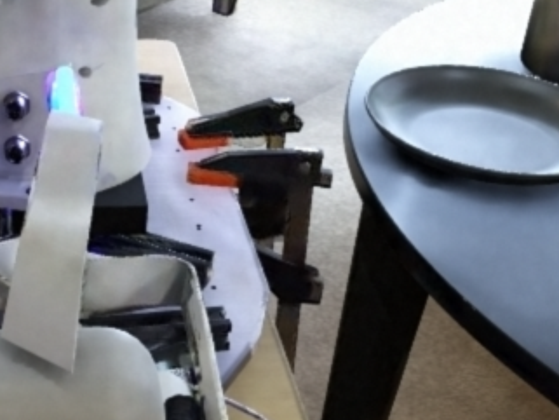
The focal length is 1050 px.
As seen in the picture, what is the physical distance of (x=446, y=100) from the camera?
36.68 inches

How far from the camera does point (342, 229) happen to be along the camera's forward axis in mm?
2238

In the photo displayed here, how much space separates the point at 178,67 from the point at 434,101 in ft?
0.839

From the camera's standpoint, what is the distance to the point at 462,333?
1.959 meters

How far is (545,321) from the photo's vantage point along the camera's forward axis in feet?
2.177

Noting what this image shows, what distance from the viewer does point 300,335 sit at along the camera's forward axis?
189.2 centimetres

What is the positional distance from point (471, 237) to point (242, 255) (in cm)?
15.8

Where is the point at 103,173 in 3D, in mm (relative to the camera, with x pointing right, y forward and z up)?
(-117, 693, 24)

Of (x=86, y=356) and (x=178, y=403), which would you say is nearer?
(x=86, y=356)

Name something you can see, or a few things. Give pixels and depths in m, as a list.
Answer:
- gray plate (464,122): 0.899 m

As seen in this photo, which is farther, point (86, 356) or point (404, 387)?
point (404, 387)

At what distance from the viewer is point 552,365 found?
625 millimetres

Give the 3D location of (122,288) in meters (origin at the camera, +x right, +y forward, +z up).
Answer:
(-0.092, 0.610, -0.046)

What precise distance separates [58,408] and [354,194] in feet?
6.440

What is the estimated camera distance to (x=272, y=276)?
2.797 feet

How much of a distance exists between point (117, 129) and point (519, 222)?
294 mm

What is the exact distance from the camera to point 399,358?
105.6 centimetres
